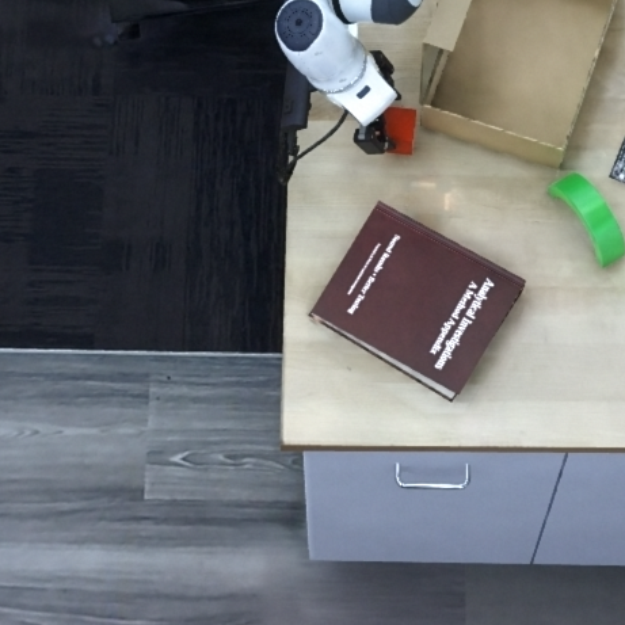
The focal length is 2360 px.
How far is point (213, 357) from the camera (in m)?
4.253
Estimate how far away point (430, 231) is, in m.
3.366
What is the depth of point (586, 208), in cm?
334.4
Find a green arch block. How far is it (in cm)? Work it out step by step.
Pixel: (594, 217)
Opposite edges: (563, 177), (619, 257)
Size in pixels = sqrt((619 - 563)**2 + (257 - 177)**2) = 98 px
True size ~ 13.9 cm
Distance from the camera = focal length * true size / size in pixels = 2360 * 13.9 / 98 = 334.7 cm
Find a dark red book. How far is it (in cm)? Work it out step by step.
Pixel: (400, 293)
Opposite edges: (345, 255), (489, 341)
Size in pixels = sqrt((489 - 345)**2 + (341 - 255)**2) = 168 px
True size ~ 23.9 cm
Distance from the camera = focal length * true size / size in pixels = 2360 * 23.9 / 168 = 335.7 cm
